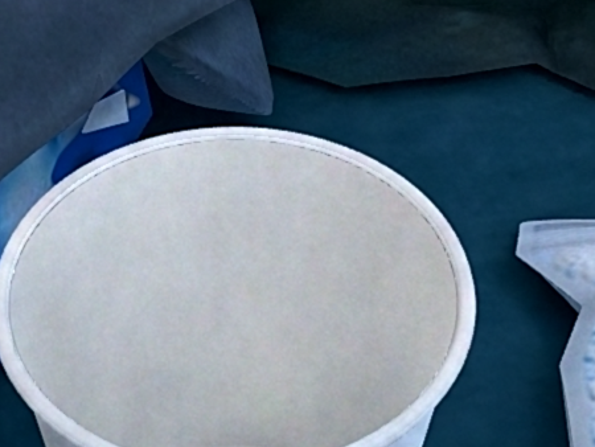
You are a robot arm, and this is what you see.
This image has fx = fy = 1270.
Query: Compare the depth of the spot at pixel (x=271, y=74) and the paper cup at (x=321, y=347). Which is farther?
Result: I'd go with the spot at pixel (x=271, y=74).
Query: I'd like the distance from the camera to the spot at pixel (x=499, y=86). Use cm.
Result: Its depth is about 36.5 centimeters.
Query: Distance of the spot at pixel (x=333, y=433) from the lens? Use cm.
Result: Roughly 25.4 centimeters.
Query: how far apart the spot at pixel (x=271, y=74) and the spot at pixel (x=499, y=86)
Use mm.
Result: Close to 65 millimeters.
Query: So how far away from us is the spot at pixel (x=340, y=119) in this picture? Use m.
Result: 0.353 meters from the camera.
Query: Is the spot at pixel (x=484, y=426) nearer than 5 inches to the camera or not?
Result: no
